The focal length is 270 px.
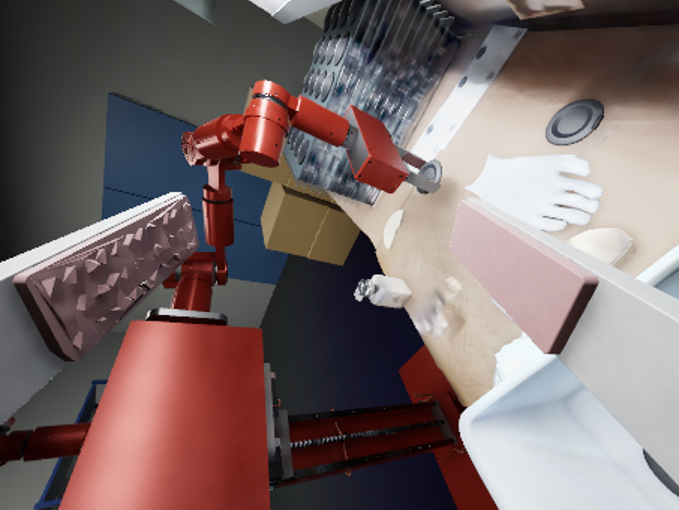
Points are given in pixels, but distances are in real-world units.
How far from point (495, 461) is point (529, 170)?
1.305 feet

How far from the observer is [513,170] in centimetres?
43.1

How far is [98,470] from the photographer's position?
1.064 feet

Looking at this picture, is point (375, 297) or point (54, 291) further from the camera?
point (375, 297)

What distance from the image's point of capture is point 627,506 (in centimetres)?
24.1

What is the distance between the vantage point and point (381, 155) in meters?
0.399

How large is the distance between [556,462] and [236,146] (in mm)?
567

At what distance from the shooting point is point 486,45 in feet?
1.787

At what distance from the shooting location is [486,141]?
49.2cm

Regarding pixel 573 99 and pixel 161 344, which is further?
pixel 161 344

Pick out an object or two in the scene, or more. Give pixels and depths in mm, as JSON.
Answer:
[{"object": "white cotton glove", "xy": [528, 200], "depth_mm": 400}, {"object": "printed paper sheets", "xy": [486, 63], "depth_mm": 534}, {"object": "dispenser bottle", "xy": [376, 288], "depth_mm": 553}, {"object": "cream half disc", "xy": [390, 233], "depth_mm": 682}, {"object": "dark round container", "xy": [582, 114], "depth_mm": 366}]

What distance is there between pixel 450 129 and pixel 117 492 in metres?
0.792

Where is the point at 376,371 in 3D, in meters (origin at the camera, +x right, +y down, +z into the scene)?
(0.257, 0.767, 1.735)

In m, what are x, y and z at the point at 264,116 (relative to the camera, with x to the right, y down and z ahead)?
(-0.093, -0.175, 0.347)

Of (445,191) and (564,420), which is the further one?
(445,191)

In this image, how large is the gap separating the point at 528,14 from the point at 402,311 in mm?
1447

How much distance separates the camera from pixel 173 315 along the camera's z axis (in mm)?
526

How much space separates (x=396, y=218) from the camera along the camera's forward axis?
673 millimetres
